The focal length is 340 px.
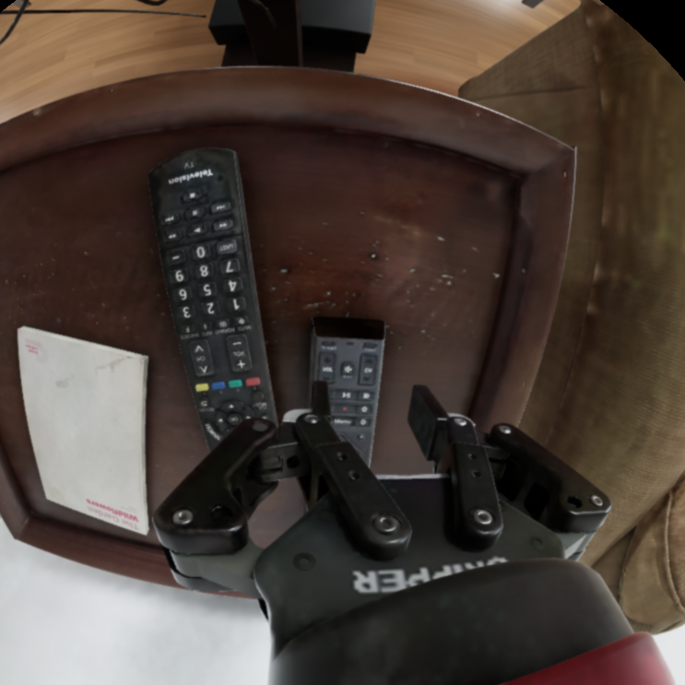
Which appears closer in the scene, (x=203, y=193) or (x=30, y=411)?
(x=203, y=193)

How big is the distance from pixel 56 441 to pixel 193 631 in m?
0.295

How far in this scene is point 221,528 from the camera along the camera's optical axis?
0.064m

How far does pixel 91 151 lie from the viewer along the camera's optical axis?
157 mm

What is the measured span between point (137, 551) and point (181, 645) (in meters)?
0.154

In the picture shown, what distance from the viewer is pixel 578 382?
341 mm

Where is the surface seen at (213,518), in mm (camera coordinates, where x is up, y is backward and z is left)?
(-42, -69, 31)

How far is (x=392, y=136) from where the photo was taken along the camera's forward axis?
0.567ft

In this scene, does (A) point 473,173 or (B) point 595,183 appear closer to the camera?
(A) point 473,173

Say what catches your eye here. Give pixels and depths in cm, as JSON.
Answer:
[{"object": "black remote", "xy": [196, 184], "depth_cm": 15.6}, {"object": "white book", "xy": [94, 423], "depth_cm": 20.5}]

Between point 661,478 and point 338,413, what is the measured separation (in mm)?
382

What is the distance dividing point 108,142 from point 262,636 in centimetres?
52.1

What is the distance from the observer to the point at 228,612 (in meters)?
0.317

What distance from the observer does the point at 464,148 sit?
173mm

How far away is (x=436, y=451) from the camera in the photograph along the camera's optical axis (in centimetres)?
13.1

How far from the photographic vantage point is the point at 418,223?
0.648 ft

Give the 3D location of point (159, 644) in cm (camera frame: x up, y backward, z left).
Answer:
(-36.1, -24.3, 21.6)

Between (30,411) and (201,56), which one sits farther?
(201,56)
